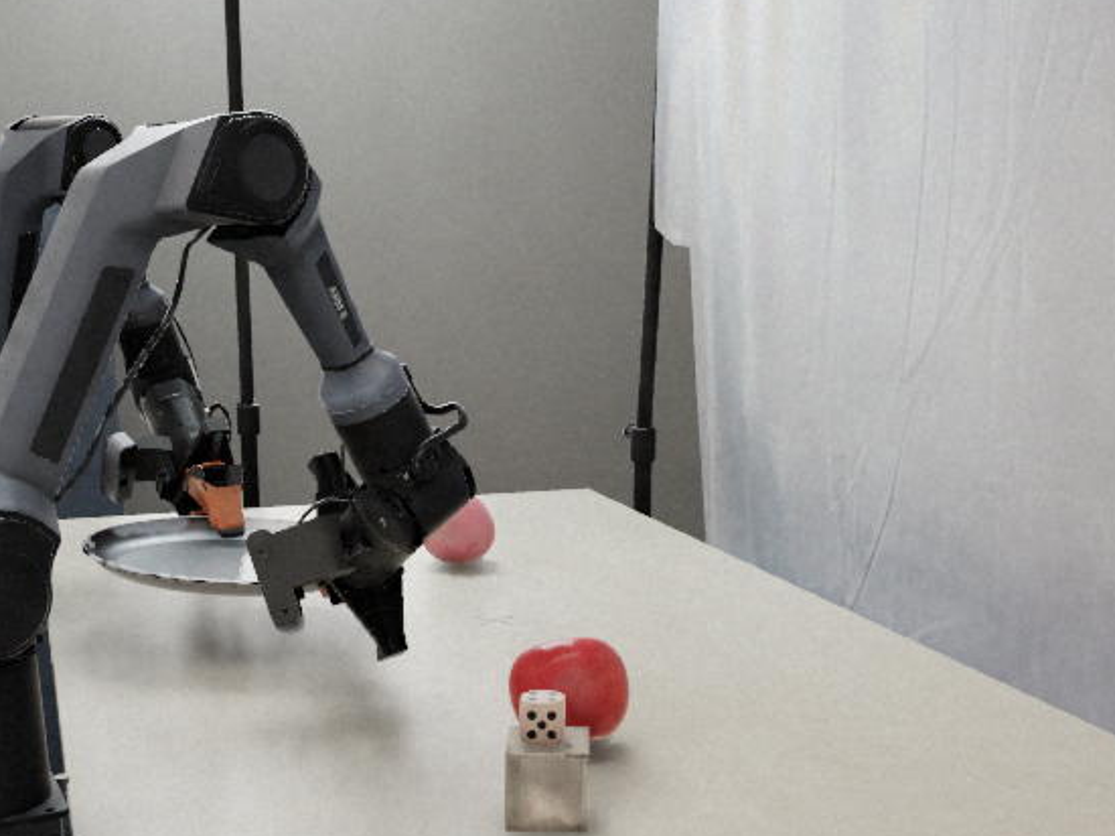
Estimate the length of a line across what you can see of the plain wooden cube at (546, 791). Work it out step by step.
Real size ≈ 5.1 cm
Edges: (546, 746), (546, 831)
Size in the image = 831 − 746 = 85 px
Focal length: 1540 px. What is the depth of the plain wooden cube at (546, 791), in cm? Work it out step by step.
Depth = focal length × real size ÷ size in the image = 1540 × 5.1 ÷ 85 = 92.4 cm
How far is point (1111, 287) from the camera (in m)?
1.135
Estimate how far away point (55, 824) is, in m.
0.826
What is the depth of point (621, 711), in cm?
101.0
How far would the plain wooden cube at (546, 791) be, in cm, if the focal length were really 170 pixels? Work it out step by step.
Depth = focal length × real size ÷ size in the image = 170 × 5.1 ÷ 85 = 10.2 cm
